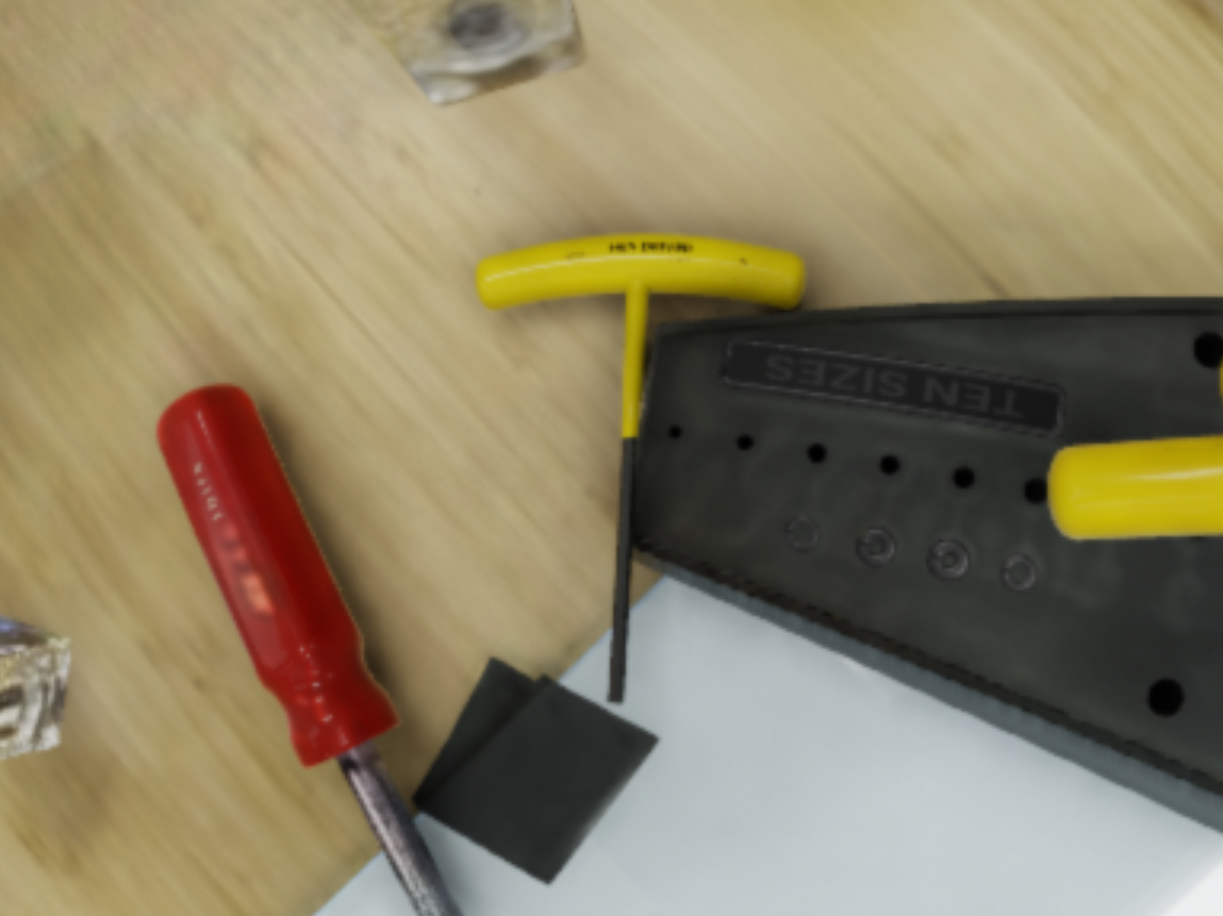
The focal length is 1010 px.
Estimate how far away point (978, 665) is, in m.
0.205
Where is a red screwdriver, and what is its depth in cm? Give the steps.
Position in the image: (346, 703)
Opposite edges: (265, 688), (363, 643)
Span in the image = √((363 - 265)² + (688 - 643)²) = 108 px
True span ≈ 2.8 cm
Depth = focal length × true span / span in the image = 1010 × 2.8 / 108 = 26.2 cm
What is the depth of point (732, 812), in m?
0.245
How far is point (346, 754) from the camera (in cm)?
24.5
